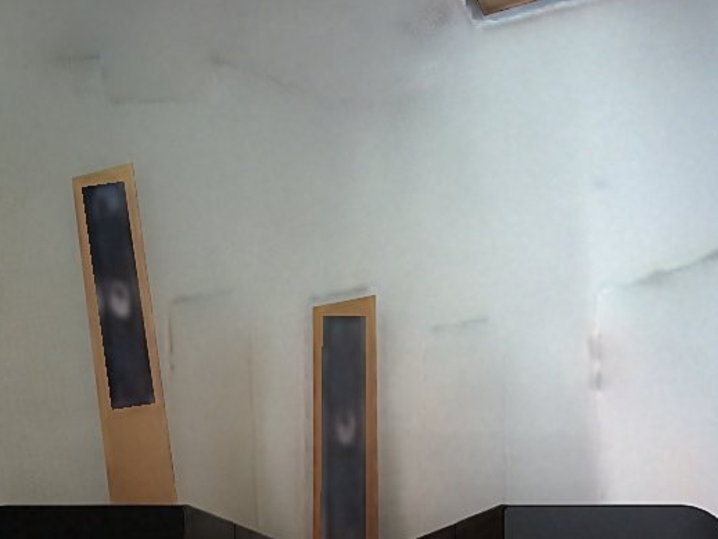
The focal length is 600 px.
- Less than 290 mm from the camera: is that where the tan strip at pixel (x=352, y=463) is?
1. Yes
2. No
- 1.
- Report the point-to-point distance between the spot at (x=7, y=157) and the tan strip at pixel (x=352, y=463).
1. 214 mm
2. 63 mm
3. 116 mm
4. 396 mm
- 3.
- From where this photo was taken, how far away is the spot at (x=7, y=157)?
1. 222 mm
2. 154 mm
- 2.
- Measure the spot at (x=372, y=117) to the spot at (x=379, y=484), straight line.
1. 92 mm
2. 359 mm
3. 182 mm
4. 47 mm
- 1.
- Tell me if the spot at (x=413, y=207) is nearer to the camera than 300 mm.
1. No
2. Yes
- 2.
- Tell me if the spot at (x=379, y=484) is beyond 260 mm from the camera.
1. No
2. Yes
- 1.
